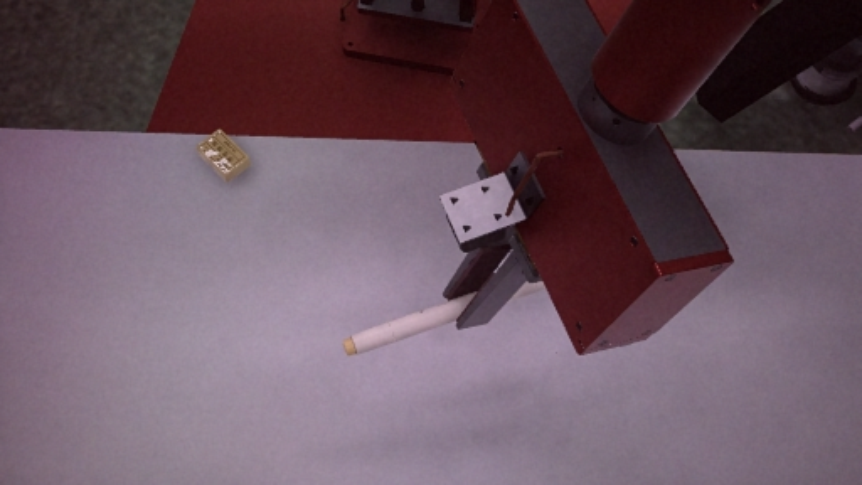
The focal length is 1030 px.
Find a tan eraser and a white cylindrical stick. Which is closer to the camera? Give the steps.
Tan eraser: pixel (234, 157), depth ≈ 71.6 cm
White cylindrical stick: pixel (452, 312), depth ≈ 58.9 cm
Comparison: 58.9 < 71.6
Closer to the camera: white cylindrical stick
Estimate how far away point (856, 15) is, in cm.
133.8
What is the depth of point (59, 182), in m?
0.715
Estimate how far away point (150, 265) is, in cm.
68.9
